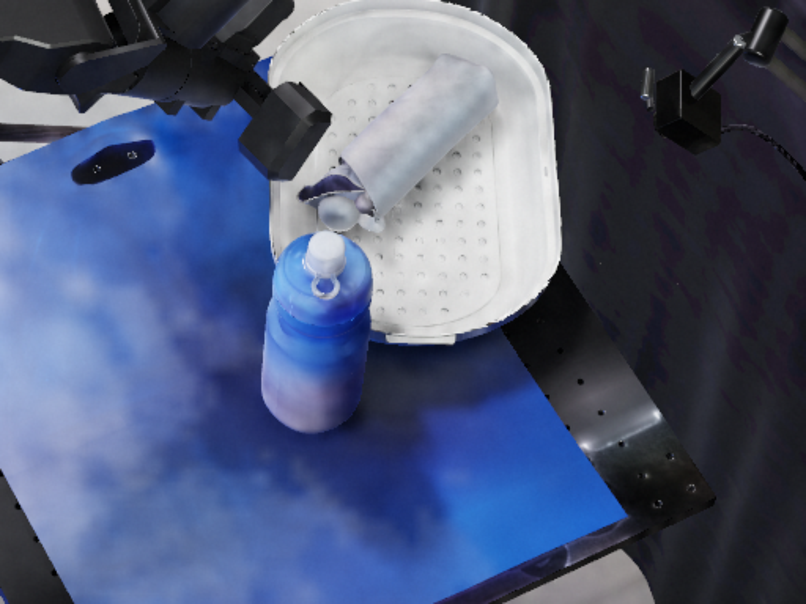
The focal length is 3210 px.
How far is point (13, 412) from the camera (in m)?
2.351
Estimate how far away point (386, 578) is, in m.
2.304
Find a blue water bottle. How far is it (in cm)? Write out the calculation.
Pixel: (299, 359)
Edge pixels: (263, 355), (364, 370)
Size in pixels = √((364 - 263)² + (370 - 355)²) = 102 px
Physical size ≈ 7.4 cm
Depth = focal length × physical size / size in pixels = 3210 × 7.4 / 102 = 232.9 cm
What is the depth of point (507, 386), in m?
2.399
